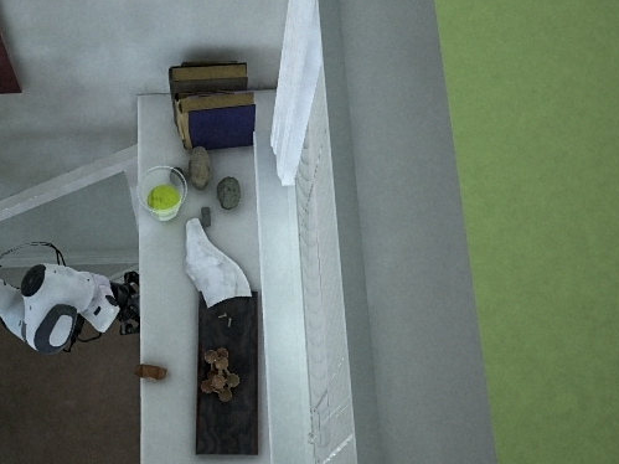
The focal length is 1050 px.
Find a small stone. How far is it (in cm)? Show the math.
Location: (196, 169)
Endpoints: (199, 146), (199, 190)
Span in the image = 190 - 146 = 44 px
Actual span ~ 8.9 cm
Distance = focal length * actual span / span in the image = 1050 * 8.9 / 44 = 212.4 cm
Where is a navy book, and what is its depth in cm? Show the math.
Location: (228, 123)
Endpoints: (178, 125), (255, 117)
Span in the image = sqrt((255 - 178)**2 + (125 - 117)**2) = 77 px
Actual span ~ 14.9 cm
Distance = focal length * actual span / span in the image = 1050 * 14.9 / 77 = 203.2 cm
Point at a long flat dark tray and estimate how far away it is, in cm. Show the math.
Location: (235, 436)
Endpoints: (197, 372), (257, 372)
Span in the image = 257 - 197 = 60 px
Actual span ~ 11.3 cm
Distance = focal length * actual span / span in the image = 1050 * 11.3 / 60 = 197.8 cm
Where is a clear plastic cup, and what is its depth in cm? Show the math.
Location: (180, 185)
Endpoints: (138, 179), (182, 202)
Span in the image = sqrt((182 - 138)**2 + (202 - 179)**2) = 50 px
Actual span ~ 9.6 cm
Distance = focal length * actual span / span in the image = 1050 * 9.6 / 50 = 201.6 cm
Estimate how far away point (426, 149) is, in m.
0.769
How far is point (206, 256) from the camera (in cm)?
201.9
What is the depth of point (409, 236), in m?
0.840
